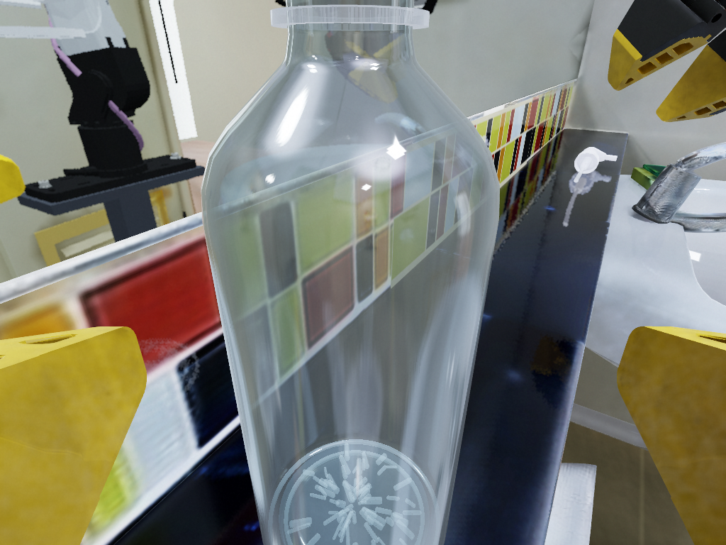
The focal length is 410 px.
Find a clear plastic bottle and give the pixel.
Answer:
(308, 248)

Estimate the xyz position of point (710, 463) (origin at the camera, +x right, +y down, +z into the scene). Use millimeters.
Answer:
(52, 29, 62)

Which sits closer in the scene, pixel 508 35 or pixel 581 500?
pixel 508 35

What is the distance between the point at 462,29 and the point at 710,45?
0.24 meters

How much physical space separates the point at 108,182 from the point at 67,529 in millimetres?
80

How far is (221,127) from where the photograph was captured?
134 mm

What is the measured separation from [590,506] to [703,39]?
401 mm

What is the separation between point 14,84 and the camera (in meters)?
0.09

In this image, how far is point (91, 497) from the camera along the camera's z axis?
0.221ft

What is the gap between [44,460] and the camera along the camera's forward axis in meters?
0.06

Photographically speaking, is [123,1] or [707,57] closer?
[123,1]

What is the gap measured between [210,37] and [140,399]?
0.10 meters

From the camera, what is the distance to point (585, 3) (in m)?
0.73

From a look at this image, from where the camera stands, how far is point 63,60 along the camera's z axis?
0.09 m

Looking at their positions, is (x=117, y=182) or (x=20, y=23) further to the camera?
(x=117, y=182)

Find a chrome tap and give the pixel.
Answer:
[694,162]

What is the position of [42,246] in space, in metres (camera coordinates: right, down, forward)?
(-0.076, -0.006, 0.099)

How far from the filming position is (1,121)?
8.6cm

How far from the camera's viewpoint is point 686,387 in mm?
66
